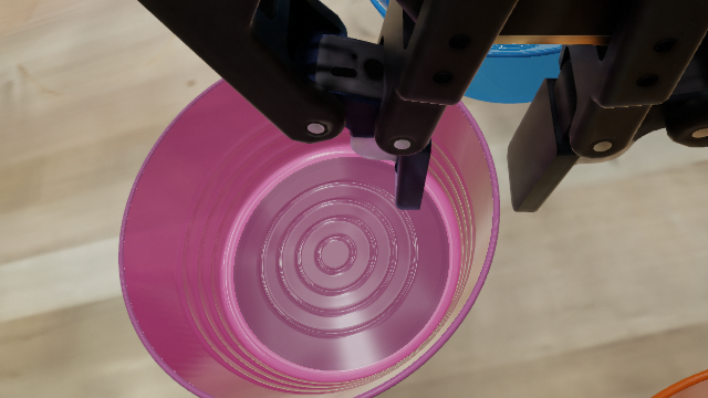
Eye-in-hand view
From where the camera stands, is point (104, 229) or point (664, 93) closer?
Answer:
point (664, 93)
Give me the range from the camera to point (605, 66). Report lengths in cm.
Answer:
9.6 centimeters
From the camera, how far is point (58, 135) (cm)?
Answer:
27.4 centimeters
